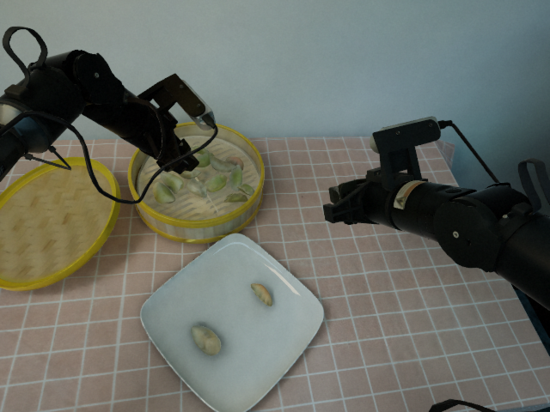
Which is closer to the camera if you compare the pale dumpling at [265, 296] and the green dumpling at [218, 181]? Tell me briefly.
Closer: the pale dumpling
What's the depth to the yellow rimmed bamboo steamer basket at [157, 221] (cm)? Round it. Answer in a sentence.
I'd estimate 63cm.
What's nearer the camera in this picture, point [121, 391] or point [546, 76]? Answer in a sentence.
I'd say point [121, 391].
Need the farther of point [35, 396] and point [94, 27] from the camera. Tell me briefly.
Farther: point [94, 27]
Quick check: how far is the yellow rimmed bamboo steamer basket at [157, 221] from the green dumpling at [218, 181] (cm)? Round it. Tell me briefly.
Around 14cm, point to point.
